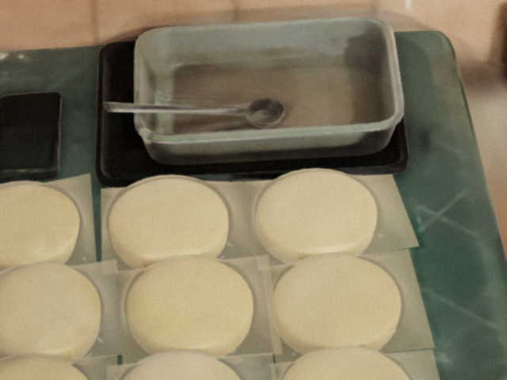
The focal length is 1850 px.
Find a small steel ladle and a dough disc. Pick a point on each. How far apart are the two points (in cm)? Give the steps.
Small steel ladle: pixel (272, 104), depth ≈ 247.7 cm
Dough disc: pixel (384, 321), depth ≈ 216.4 cm
Offset in the image plane ≈ 29.7 cm
Depth offset = 247.7 - 216.4 = 31.3 cm
Total distance = sqrt(offset in the image plane^2 + depth offset^2) = sqrt(29.7^2 + 31.3^2) = 43.1 cm
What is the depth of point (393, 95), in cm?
242.9
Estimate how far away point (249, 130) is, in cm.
235.0
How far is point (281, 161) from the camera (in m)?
2.409
